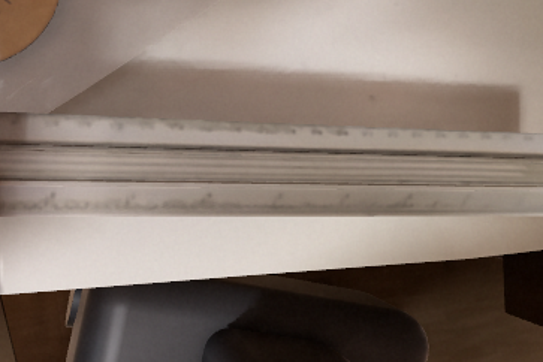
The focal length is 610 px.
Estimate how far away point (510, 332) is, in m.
1.137
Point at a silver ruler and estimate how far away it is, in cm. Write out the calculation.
Location: (168, 156)
Endpoints: (200, 119), (200, 216)
Size in pixels = 216 - 119 = 97 px
Actual size ≈ 3.2 cm
Distance from the camera = focal length × actual size / size in pixels = 610 × 3.2 / 97 = 20.1 cm
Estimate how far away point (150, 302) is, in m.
0.738
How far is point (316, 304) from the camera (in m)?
0.806
